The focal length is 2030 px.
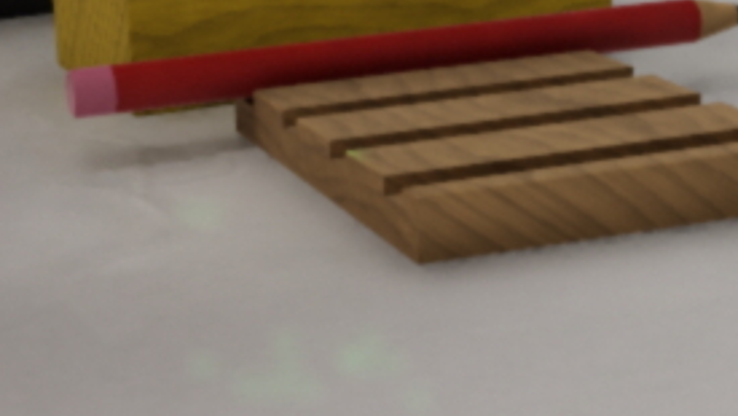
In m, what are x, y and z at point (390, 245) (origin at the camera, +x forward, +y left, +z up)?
(0.294, -0.003, -0.005)

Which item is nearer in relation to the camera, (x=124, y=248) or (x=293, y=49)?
(x=124, y=248)

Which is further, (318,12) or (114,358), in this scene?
(318,12)

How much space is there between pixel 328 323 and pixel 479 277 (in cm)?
2.6

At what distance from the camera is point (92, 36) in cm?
39.3

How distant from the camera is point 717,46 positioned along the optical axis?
416 millimetres

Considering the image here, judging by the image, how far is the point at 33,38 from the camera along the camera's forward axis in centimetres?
45.2

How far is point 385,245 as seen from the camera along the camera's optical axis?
29.4 cm

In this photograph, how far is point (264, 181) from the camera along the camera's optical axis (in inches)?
13.00

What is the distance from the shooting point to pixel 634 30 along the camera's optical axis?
1.212ft

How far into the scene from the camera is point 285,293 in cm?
27.5

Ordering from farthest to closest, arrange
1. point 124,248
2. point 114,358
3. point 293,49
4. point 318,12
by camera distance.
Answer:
point 318,12 > point 293,49 > point 124,248 > point 114,358

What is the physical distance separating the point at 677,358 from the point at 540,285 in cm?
3.2

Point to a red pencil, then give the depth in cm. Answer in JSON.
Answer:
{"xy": [89, 97], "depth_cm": 33.6}

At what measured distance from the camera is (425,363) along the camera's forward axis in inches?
9.76

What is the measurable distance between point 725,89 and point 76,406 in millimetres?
180

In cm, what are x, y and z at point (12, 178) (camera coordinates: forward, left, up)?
(33.7, 6.0, 0.5)

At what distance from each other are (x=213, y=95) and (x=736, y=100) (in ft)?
0.317
